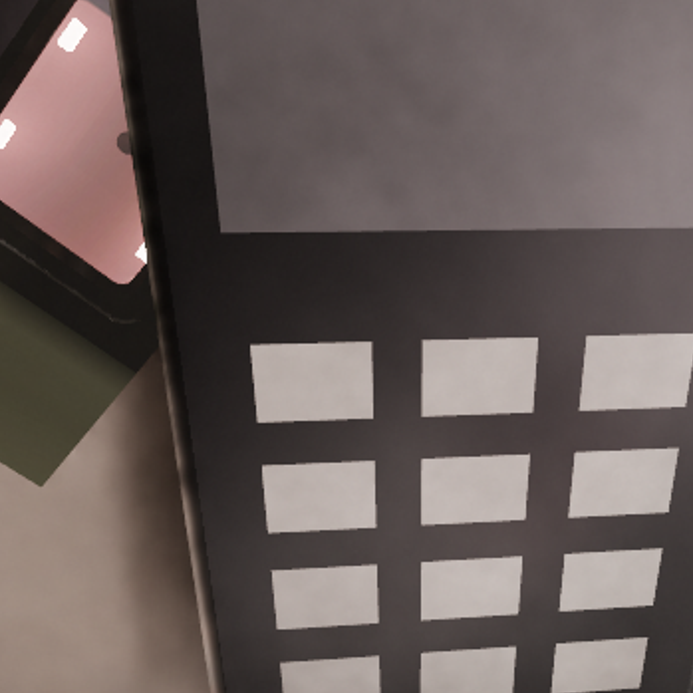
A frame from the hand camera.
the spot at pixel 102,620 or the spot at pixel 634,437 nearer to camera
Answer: The spot at pixel 634,437
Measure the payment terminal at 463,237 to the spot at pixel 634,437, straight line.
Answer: About 35 millimetres
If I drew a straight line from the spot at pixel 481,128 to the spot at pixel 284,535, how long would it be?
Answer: About 56 millimetres
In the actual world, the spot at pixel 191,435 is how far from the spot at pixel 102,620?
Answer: About 62 millimetres
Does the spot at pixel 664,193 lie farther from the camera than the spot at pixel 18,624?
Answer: No
